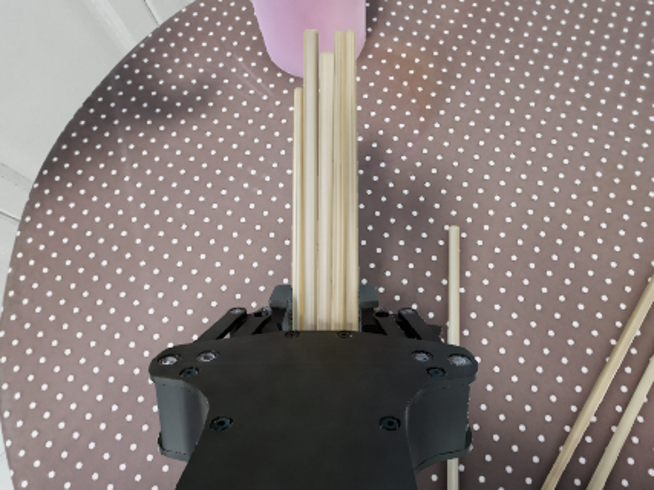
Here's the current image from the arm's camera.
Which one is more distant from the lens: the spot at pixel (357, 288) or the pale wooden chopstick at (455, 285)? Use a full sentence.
When the spot at pixel (357, 288) and the pale wooden chopstick at (455, 285) are compared by camera distance, the farther is the pale wooden chopstick at (455, 285).
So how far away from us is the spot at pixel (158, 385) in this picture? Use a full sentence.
Along the camera's viewing axis, the spot at pixel (158, 385) is 10.9 cm out.
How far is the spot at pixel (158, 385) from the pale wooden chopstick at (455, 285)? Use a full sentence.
The 3D distance between the spot at pixel (158, 385) and the pale wooden chopstick at (455, 285) comes to 20.3 cm.
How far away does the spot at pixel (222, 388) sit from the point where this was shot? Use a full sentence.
The spot at pixel (222, 388) sits 10.3 cm from the camera.
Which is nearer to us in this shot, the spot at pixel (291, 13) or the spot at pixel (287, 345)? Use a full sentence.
Comparing the spot at pixel (291, 13) with the spot at pixel (287, 345), the nearer to the camera is the spot at pixel (287, 345).
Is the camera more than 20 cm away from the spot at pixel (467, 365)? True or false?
False
